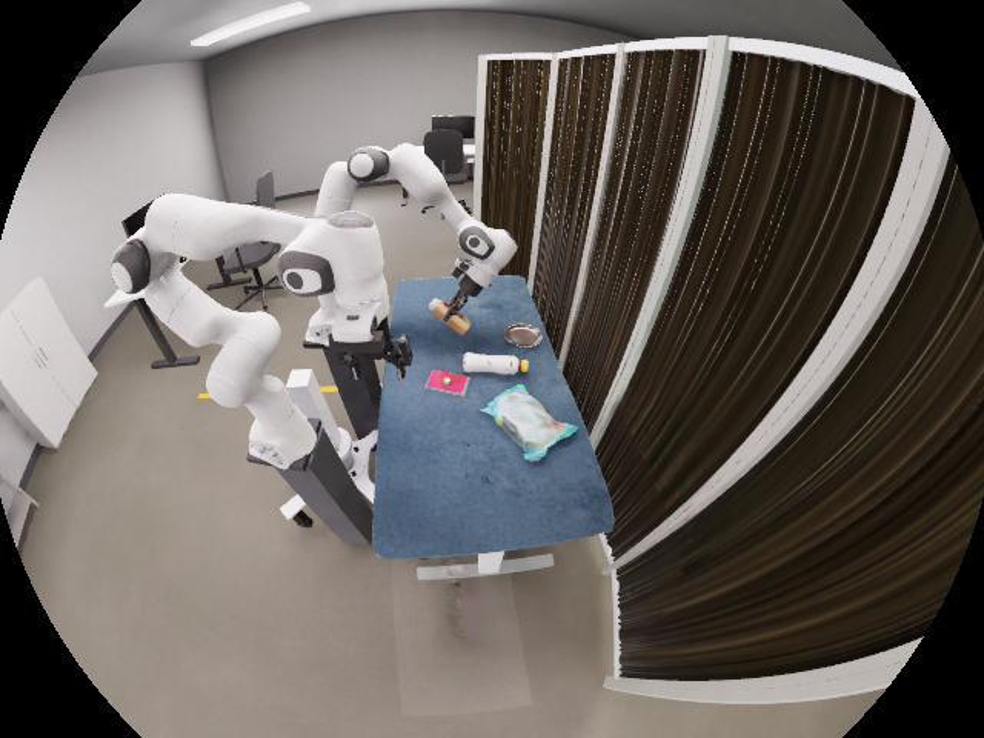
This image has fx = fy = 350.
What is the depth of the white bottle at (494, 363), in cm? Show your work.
Actual size ≈ 18.4 cm
Opposite edges: (462, 361), (521, 365)
Size in the image = √((521 − 462)² + (365 − 361)²) = 59 px
Depth = focal length × actual size ÷ size in the image = 350 × 18.4 ÷ 59 = 109.2 cm
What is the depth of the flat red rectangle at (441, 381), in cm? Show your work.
Actual size ≈ 12.6 cm
Opposite edges: (428, 379), (467, 386)
Size in the image = √((467 − 428)² + (386 − 379)²) = 40 px
Depth = focal length × actual size ÷ size in the image = 350 × 12.6 ÷ 40 = 110.2 cm
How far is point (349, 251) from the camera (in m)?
0.454
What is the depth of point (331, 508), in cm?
105.3
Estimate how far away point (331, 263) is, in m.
0.466
